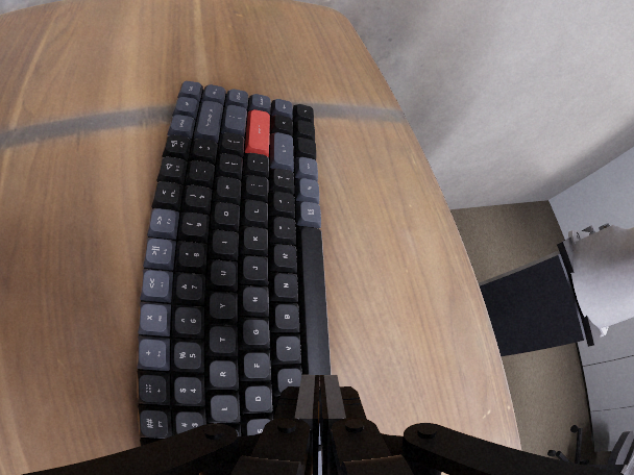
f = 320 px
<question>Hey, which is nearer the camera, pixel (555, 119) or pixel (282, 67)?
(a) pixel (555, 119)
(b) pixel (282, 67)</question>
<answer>b</answer>
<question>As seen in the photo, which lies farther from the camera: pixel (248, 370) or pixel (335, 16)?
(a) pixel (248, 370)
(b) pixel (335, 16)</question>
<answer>b</answer>
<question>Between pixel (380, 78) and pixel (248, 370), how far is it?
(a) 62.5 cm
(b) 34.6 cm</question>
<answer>b</answer>
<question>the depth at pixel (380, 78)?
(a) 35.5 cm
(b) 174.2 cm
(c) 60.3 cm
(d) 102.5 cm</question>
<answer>a</answer>
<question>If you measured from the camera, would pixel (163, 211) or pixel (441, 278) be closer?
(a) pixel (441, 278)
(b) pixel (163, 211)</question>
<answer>b</answer>
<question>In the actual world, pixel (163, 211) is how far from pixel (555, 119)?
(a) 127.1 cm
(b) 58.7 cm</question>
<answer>a</answer>
